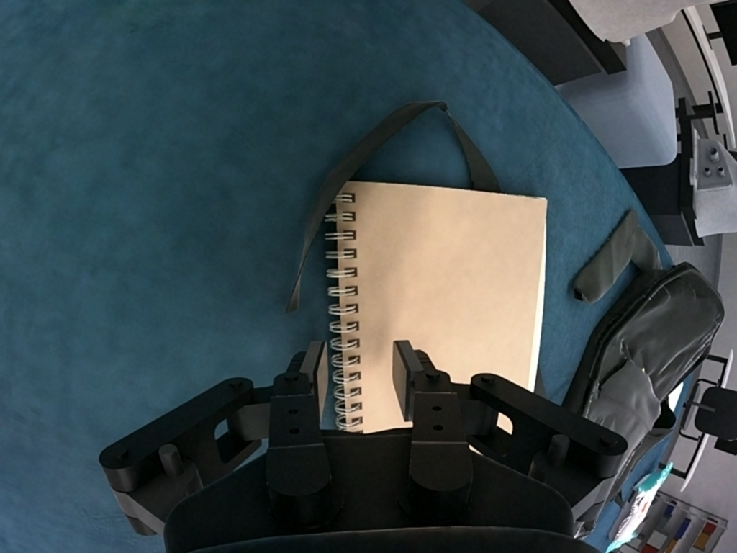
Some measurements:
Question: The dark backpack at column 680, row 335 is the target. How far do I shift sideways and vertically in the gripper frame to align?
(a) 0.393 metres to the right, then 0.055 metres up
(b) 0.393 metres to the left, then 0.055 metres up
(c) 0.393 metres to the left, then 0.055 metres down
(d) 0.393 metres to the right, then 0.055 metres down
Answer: d

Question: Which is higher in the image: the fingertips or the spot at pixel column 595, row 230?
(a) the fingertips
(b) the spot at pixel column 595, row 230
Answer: b

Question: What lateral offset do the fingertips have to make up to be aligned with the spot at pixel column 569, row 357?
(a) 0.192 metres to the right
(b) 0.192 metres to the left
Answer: a

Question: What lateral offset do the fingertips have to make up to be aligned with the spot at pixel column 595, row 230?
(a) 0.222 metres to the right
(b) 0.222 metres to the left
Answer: a

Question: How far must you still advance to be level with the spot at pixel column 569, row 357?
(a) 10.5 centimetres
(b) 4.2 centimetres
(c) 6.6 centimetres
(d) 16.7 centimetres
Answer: a

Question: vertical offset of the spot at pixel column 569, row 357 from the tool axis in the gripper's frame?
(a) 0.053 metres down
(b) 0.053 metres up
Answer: a

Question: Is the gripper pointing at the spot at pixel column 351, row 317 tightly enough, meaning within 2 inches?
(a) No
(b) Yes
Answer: b

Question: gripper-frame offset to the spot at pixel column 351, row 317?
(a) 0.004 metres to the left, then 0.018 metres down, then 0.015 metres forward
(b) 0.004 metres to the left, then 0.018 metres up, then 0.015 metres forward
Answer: b

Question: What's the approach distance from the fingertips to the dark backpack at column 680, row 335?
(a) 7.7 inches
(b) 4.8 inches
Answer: b

